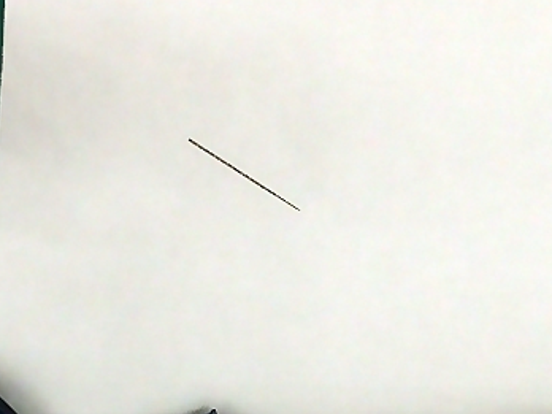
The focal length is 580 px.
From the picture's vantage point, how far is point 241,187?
0.700 feet

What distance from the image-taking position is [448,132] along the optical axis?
0.235 m

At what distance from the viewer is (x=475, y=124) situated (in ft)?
0.782

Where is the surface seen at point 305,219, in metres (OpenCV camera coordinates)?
(0.012, 0.005, 0.222)

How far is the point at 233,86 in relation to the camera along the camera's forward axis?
208mm

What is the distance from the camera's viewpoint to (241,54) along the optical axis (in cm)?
20.7

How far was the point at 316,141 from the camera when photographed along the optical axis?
21.9 centimetres

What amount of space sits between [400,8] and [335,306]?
118mm

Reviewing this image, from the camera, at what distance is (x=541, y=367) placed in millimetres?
267

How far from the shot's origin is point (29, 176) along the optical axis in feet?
0.634

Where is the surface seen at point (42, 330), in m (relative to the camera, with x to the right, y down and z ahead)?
(-0.077, 0.042, 0.200)

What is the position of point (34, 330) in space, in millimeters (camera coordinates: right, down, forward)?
(-79, 41, 199)

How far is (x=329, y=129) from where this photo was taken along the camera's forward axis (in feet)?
0.722

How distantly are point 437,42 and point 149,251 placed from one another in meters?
0.135
